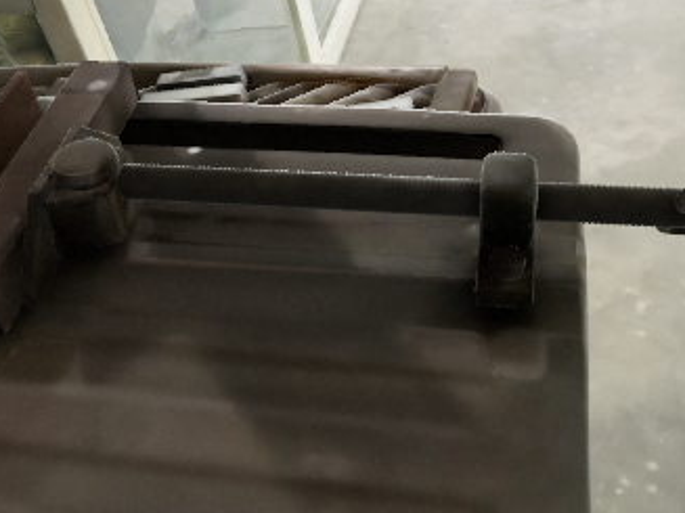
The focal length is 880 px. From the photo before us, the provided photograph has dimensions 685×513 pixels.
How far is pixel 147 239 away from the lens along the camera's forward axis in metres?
0.410

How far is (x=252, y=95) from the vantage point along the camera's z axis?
1.936 feet

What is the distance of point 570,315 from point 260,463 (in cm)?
13.6

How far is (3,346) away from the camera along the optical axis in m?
0.371

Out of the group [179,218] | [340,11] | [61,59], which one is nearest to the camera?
[179,218]

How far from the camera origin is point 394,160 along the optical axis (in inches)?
17.18

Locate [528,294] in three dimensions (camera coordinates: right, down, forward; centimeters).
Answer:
(7.4, 1.5, 35.3)

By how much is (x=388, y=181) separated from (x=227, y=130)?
6.23 inches

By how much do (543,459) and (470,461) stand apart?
0.083 ft

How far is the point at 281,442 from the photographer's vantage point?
325mm

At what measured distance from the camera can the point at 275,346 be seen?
358 millimetres

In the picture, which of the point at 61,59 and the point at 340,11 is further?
the point at 340,11

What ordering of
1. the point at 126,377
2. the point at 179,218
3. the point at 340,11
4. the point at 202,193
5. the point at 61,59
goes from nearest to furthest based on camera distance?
1. the point at 126,377
2. the point at 202,193
3. the point at 179,218
4. the point at 61,59
5. the point at 340,11

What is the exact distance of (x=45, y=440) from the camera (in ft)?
1.095

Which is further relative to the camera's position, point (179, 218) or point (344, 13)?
point (344, 13)

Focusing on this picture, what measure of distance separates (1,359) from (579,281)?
242 millimetres

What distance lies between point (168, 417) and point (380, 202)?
12.3cm

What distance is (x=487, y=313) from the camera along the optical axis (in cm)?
36.1

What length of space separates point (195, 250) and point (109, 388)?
0.261 ft

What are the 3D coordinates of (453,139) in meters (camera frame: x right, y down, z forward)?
(0.060, -0.064, 0.477)

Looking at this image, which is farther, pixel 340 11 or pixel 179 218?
pixel 340 11

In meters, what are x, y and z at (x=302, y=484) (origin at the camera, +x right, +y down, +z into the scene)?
(-0.014, 0.080, 0.313)

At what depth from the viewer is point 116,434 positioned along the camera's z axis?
33.3 centimetres
